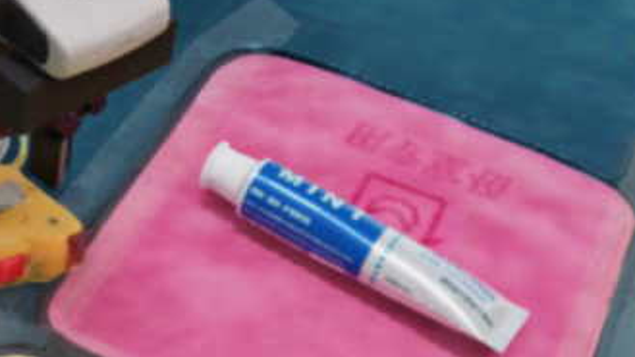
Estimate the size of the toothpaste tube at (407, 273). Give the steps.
Physical span ≈ 17.2 cm
Edge pixels: (243, 180), (515, 335)
Span in the image = √((515 − 243)² + (335 − 180)²) = 313 px
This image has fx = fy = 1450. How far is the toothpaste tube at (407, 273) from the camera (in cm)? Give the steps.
Distance from the camera = focal length × physical span / span in the image = 1450 × 17.2 / 313 = 79.7 cm
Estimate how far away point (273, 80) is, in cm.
93.9
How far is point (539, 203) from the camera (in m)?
0.885
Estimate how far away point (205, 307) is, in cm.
78.5
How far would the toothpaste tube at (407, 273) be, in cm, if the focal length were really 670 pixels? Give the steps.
Distance from the camera = focal length × physical span / span in the image = 670 × 17.2 / 313 = 36.8 cm
